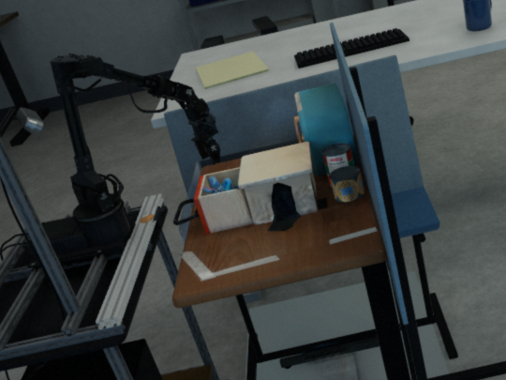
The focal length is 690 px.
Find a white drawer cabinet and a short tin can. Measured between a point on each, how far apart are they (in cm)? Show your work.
White drawer cabinet: at (277, 186), depth ≈ 137.7 cm
Short tin can: at (350, 189), depth ≈ 140.7 cm
Offset across the image ≈ 14.6 cm
Depth offset = 140.7 − 137.7 = 3.0 cm
Total distance = √(offset across the image² + depth offset²) = √(14.6² + 3.0²) = 14.9 cm
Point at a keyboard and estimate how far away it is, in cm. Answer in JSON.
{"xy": [363, 45], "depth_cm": 215.2}
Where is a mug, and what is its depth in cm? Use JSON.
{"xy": [482, 6], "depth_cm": 206.5}
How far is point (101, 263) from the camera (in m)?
1.39
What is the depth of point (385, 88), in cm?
178.7
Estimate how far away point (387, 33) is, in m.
2.23
